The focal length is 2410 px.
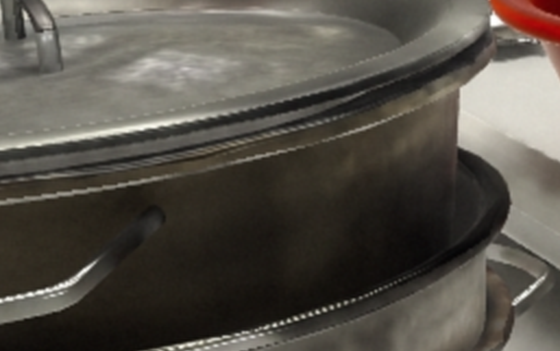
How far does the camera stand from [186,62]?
248mm

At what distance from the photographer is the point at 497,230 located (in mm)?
247

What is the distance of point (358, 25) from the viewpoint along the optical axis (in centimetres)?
27.1

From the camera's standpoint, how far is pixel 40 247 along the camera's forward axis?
0.712 feet

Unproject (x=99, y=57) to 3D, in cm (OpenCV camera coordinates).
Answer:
(-1.9, -1.2, 25.2)

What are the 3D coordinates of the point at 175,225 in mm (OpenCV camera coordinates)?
(-9, 5, 219)

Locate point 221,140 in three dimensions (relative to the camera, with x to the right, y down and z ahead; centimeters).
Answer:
(-0.5, -0.3, 21.7)

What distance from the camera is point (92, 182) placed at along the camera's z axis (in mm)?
212

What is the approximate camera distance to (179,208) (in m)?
0.22

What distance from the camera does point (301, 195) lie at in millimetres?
225

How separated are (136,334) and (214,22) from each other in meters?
0.06

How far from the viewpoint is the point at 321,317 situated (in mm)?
223

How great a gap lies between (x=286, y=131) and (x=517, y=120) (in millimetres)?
397

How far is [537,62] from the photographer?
67.4 cm
